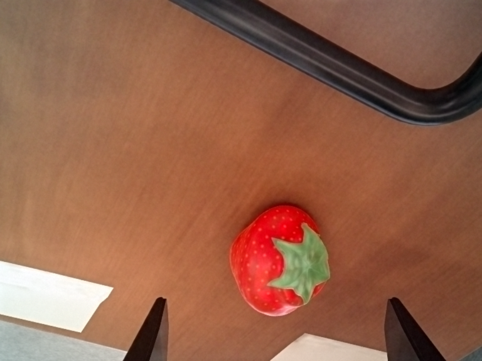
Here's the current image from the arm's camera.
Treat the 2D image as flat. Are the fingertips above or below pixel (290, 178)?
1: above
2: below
2
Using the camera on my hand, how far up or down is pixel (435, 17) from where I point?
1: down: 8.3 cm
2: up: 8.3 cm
2
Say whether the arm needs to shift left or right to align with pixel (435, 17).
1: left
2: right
2
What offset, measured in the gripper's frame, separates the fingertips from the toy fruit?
Left: 0.0 cm, then up: 0.1 cm, then forward: 3.3 cm
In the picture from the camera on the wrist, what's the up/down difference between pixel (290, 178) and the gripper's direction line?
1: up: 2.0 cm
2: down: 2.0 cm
1
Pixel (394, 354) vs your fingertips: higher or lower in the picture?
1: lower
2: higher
1
